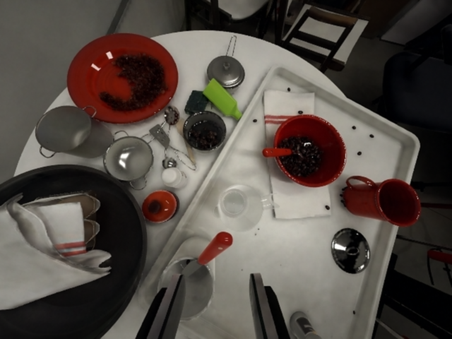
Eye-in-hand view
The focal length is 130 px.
Question: In this picture, how far from the camera is the grey shaker seen at x=297, y=318 (cm)? Answer in a sentence.
Answer: The depth of the grey shaker seen at x=297, y=318 is 26.9 cm.

Question: Let's figure out how wide the red plate seen at x=91, y=80 is. I need it in cm. Answer in a sentence.
Answer: The width of the red plate seen at x=91, y=80 is about 26.1 cm.

Question: What's the range from the camera to the grey metal container seen at x=51, y=135 (cm)? Answer in a sentence.
Answer: The distance between the camera and the grey metal container seen at x=51, y=135 comes out to 26.6 cm.

Question: If I'm looking through this camera, how far away is the orange lidded container seen at x=159, y=209 (cm)? Answer in a sentence.
Answer: The orange lidded container seen at x=159, y=209 is at a depth of 25.4 cm.

